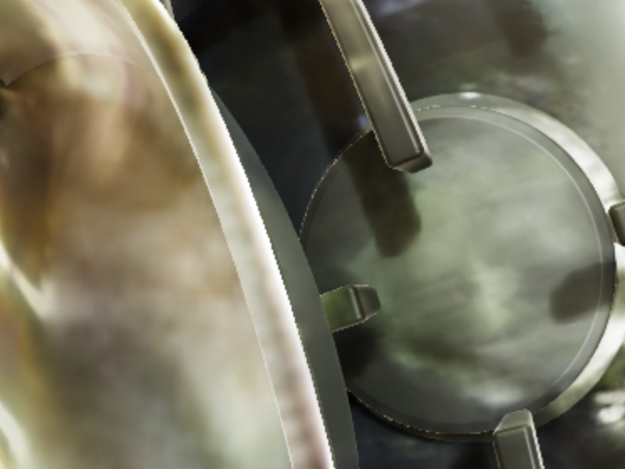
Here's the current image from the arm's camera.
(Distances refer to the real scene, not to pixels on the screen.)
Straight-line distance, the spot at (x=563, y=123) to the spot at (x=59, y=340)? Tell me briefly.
Best guess: 0.164 m.
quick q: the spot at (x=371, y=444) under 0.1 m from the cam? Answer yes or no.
no
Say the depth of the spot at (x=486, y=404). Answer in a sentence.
Its depth is about 0.117 m.
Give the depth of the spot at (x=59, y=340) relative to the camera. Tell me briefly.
Somewhere near 0.144 m.
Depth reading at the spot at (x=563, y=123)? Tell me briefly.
Roughly 0.125 m.
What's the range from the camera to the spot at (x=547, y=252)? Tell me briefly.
Close to 0.111 m.
